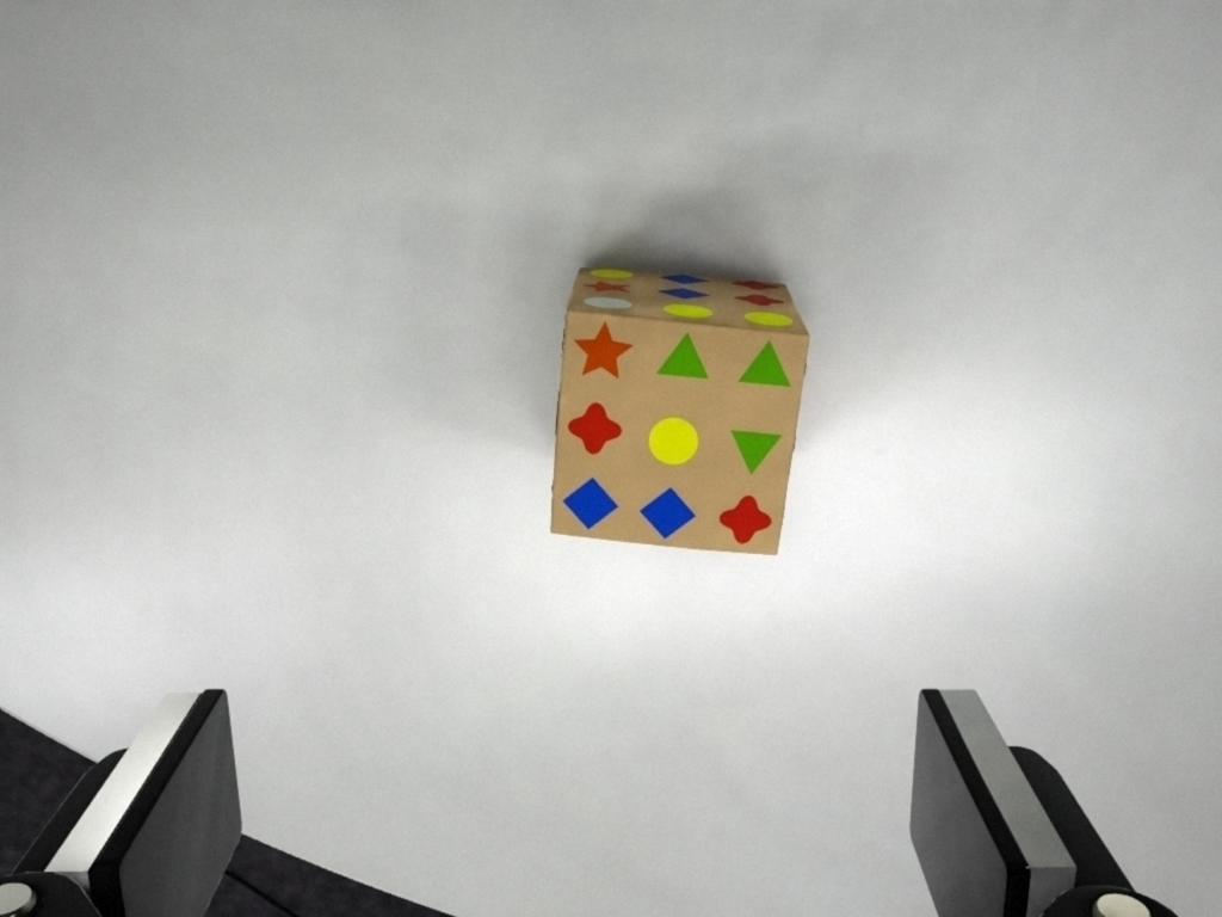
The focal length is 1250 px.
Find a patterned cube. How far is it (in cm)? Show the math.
Location: (710, 424)
Edges: (558, 399), (796, 422)
Size in the image = √((796 - 558)² + (422 - 399)²) = 239 px
Actual size ≈ 5.3 cm
Distance from the camera = focal length · actual size / size in the image = 1250 · 5.3 / 239 = 27.7 cm
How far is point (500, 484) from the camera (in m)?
0.344
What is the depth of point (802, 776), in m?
0.370
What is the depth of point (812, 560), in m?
0.347
